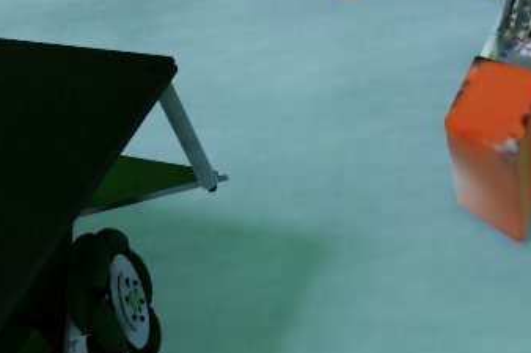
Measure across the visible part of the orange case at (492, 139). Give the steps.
Physical span ≈ 19.1 cm
Edges: (485, 221), (500, 61)
Apparent span = √((500 − 485)² + (221 − 61)²) = 161 px
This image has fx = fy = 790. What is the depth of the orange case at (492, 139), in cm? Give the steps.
Depth = focal length × physical span / apparent span = 790 × 19.1 / 161 = 93.7 cm
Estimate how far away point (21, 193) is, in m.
0.699
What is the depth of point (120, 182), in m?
0.933
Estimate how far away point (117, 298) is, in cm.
85.4
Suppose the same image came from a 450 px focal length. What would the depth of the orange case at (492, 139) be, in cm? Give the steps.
Depth = focal length × physical span / apparent span = 450 × 19.1 / 161 = 53.4 cm
